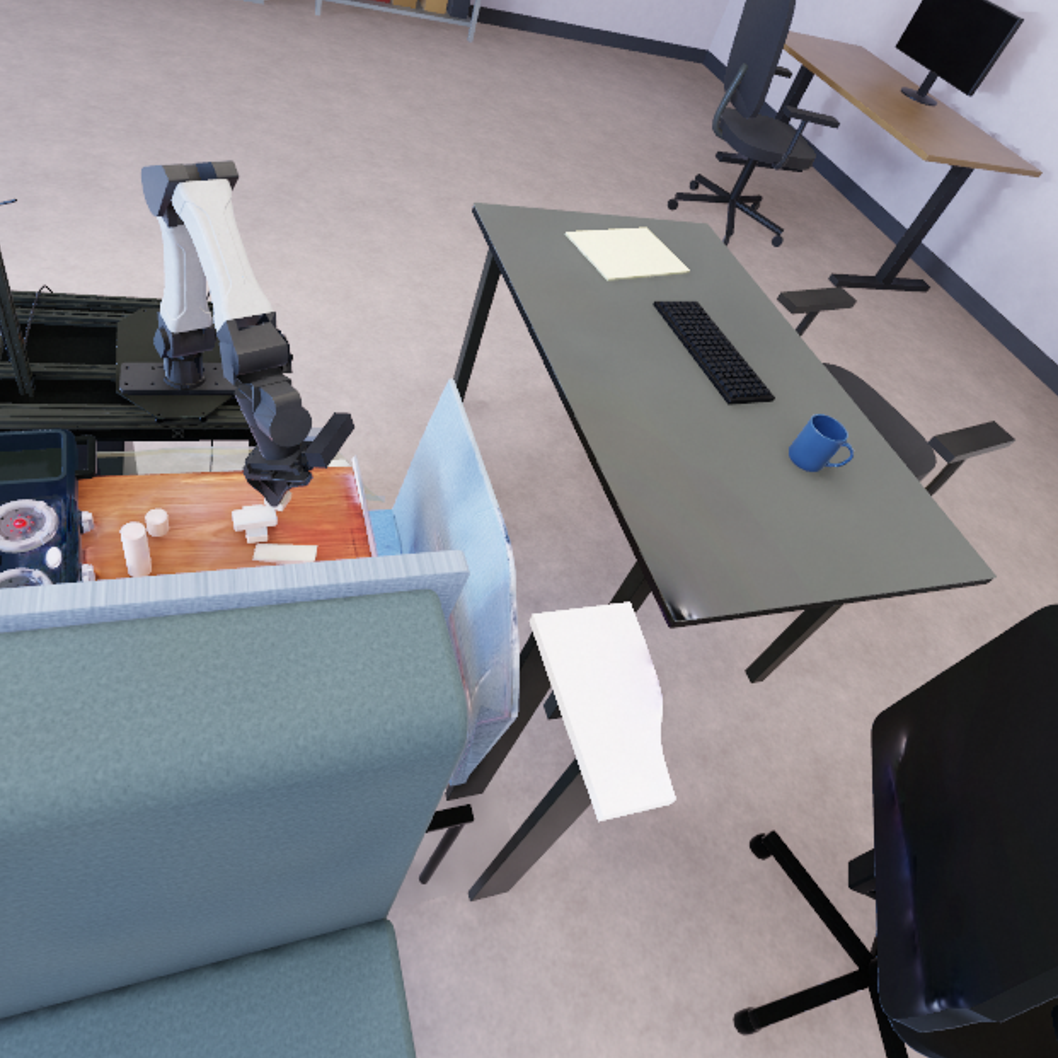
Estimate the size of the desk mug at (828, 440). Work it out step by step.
True size ≈ 11.9 cm
Opposite edges: (806, 471), (841, 424)
Size in pixels = √((841 - 806)² + (471 - 424)²) = 59 px
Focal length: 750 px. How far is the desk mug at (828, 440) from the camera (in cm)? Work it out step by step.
Depth = focal length × true size / size in pixels = 750 × 11.9 / 59 = 151.3 cm
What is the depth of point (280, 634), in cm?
72.5
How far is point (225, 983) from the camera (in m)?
0.990
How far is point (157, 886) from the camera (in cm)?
76.4
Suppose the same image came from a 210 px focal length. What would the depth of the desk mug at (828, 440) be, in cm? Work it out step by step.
Depth = focal length × true size / size in pixels = 210 × 11.9 / 59 = 42.4 cm
